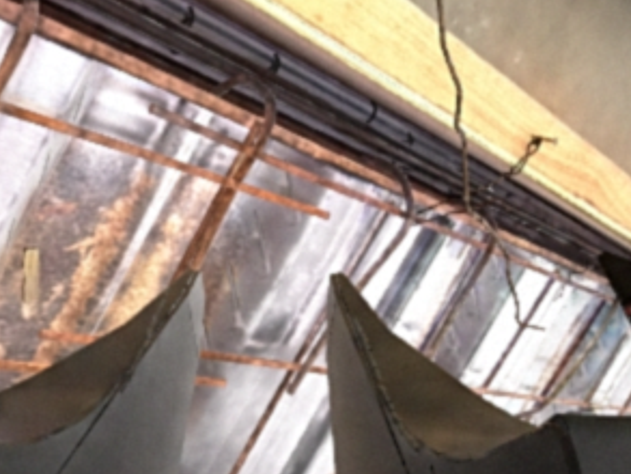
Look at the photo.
front-most of the spot at pixel (520,447), the dark wire tie at (440,5): spot at pixel (520,447)
camera range to the spot at pixel (291,436) (inches): 24.8
measured depth of the spot at pixel (545,166) (inches): 19.9
depth order the spot at pixel (453,216) vs the spot at pixel (472,117) - farther: spot at pixel (453,216)
Distance (the spot at pixel (472,117), the dark wire tie at (440,5)) (inches): 8.5
